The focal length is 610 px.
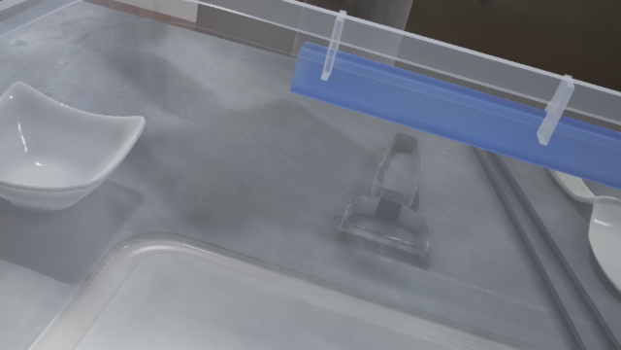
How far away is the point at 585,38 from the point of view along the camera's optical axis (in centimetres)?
176.3

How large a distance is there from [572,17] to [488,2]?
0.243 meters

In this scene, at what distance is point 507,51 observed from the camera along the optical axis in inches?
71.50

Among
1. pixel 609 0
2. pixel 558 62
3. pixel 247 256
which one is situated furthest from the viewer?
pixel 558 62

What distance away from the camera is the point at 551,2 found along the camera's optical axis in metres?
1.728

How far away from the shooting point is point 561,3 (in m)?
1.725

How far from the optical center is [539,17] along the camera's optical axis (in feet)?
5.750

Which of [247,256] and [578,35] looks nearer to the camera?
[247,256]

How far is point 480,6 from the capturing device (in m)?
1.763

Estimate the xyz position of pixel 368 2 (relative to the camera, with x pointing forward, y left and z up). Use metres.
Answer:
(0.856, -0.082, 0.243)

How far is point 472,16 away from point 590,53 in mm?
366

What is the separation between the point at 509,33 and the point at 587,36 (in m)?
0.218

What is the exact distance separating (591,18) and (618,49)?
12.6 cm

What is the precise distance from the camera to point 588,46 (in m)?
1.773

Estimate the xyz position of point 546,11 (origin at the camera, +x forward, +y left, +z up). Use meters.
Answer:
(1.742, -0.679, 0.470)

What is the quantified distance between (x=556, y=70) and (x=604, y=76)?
0.464 feet

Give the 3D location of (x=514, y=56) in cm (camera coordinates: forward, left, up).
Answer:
(182.2, -61.4, 35.4)

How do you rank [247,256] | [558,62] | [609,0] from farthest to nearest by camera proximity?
[558,62]
[609,0]
[247,256]

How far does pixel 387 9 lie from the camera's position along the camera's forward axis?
868mm

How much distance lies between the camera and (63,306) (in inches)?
10.90

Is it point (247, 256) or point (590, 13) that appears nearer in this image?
point (247, 256)

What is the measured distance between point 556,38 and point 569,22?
54mm

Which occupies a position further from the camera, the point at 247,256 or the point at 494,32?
the point at 494,32
